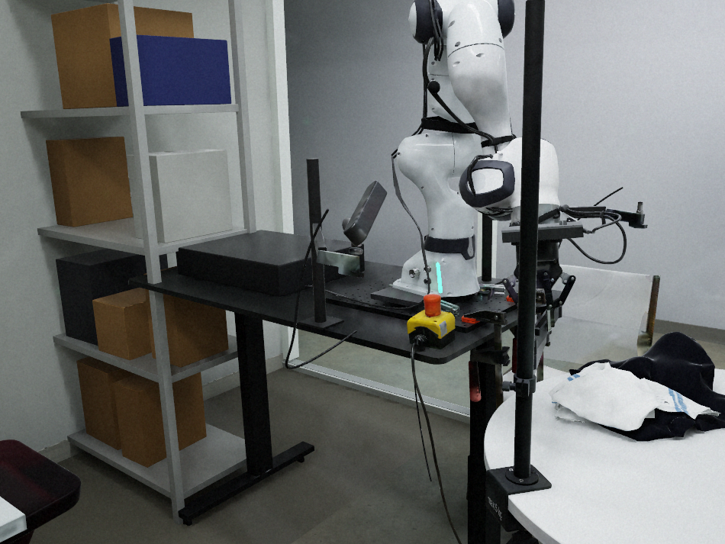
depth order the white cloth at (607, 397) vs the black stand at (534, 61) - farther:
The white cloth
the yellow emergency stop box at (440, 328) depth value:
1.38 m
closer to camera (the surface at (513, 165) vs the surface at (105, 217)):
The surface at (513, 165)
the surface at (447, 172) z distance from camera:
1.57 m
